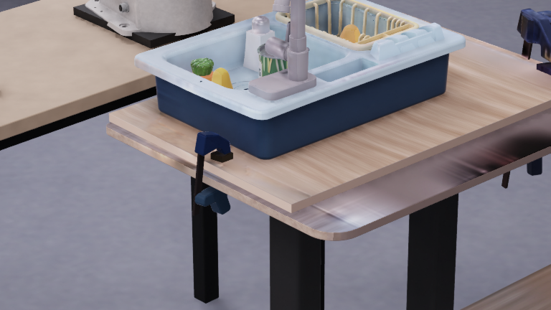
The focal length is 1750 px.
What's the z-distance of the yellow dish rack at (363, 47) from the camera (metres)? Roughly is fine.
Around 2.4 m.
Which is closer: the blue clamp at (202, 146), point (46, 3)?
The blue clamp at (202, 146).
What is the true 3D distance from the blue clamp at (202, 146) to the yellow dish rack at (363, 47) (metres)? Roughly is fine.
Around 0.3 m.
Depth check: which is nearer the camera, point (85, 17) or point (374, 98)?
Point (374, 98).
Tell me the distance from the viewpoint to point (373, 73). [metres] Roughly is fine.
Around 2.3 m.
Is point (316, 43) in excess of 2 m from the lens?
Yep.
